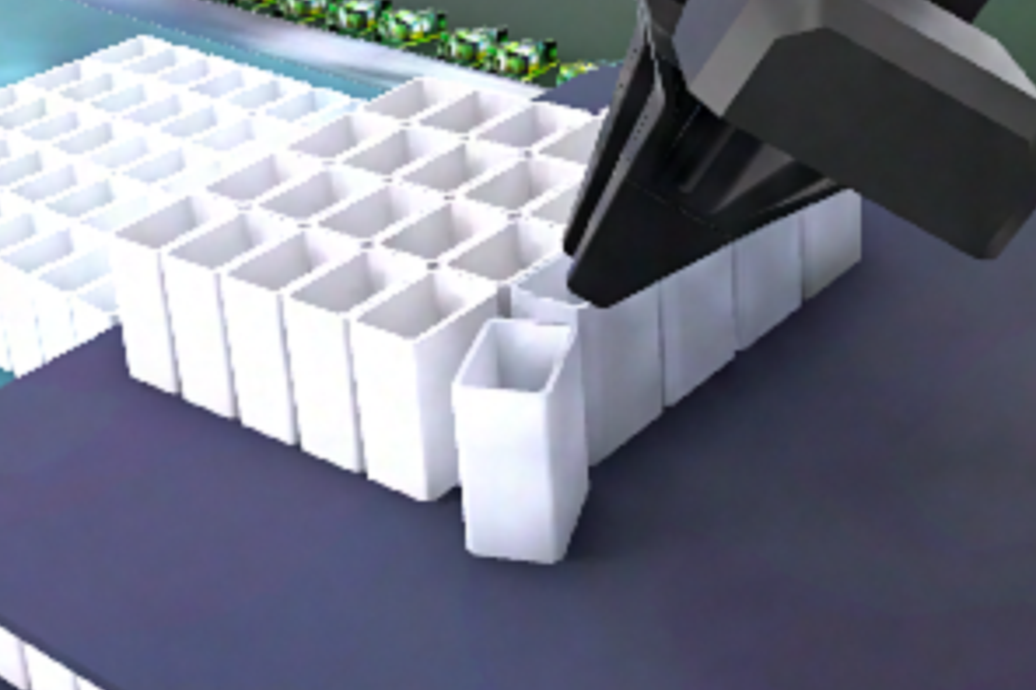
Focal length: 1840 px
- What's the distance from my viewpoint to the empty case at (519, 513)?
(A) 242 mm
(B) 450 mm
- (B)
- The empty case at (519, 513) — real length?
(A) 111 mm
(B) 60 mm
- (B)
